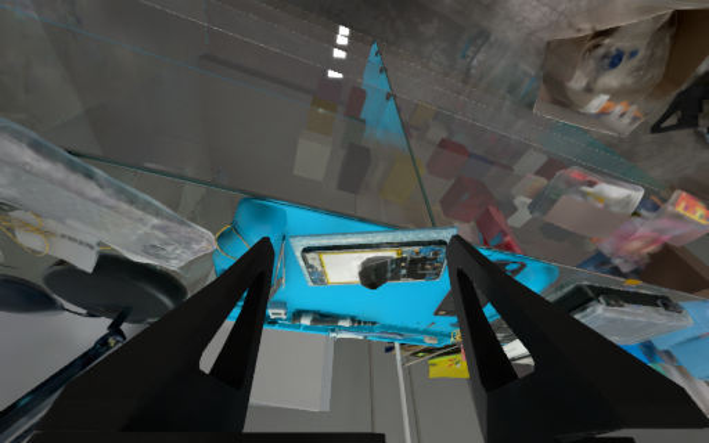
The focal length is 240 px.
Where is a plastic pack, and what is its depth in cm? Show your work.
Location: (603, 198)
Edges: (543, 188), (630, 216)
Span in the image = √((630 - 543)² + (216 - 188)²) = 91 px
Physical span ≈ 20.0 cm
Distance from the camera = focal length · physical span / span in the image = 240 · 20.0 / 91 = 52.7 cm
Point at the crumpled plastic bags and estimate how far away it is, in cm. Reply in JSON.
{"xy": [639, 68], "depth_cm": 111.2}
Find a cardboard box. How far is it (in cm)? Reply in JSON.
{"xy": [612, 14], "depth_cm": 99.0}
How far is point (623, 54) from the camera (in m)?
1.092
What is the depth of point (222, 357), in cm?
9.9
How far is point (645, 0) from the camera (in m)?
1.055
